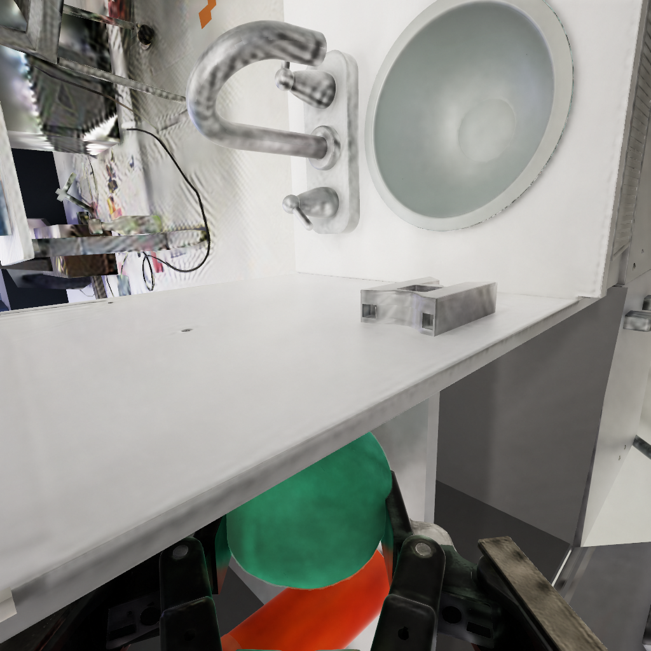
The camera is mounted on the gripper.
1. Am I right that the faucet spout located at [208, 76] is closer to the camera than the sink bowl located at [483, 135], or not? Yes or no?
Yes
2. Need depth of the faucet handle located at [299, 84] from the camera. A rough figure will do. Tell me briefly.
It's roughly 34 cm from the lens.
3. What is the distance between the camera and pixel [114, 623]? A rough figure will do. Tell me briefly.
Pixel [114, 623] sits about 10 cm away.
